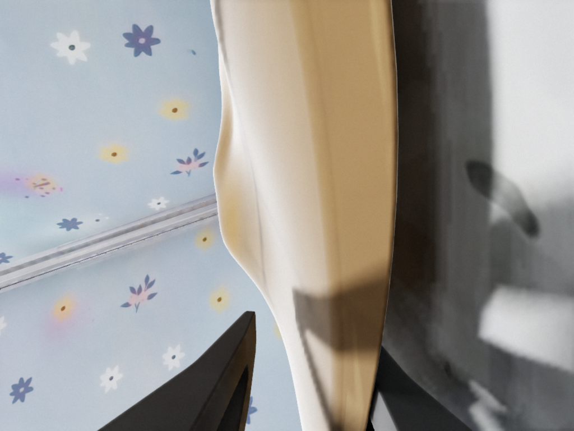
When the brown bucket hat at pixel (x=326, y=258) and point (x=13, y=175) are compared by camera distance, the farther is point (x=13, y=175).
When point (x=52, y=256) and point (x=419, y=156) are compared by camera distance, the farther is point (x=52, y=256).
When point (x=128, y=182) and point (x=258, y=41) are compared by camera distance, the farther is point (x=128, y=182).
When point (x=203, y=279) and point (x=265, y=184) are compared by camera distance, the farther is point (x=203, y=279).
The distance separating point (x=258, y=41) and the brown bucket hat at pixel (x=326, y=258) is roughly 1.7 inches.
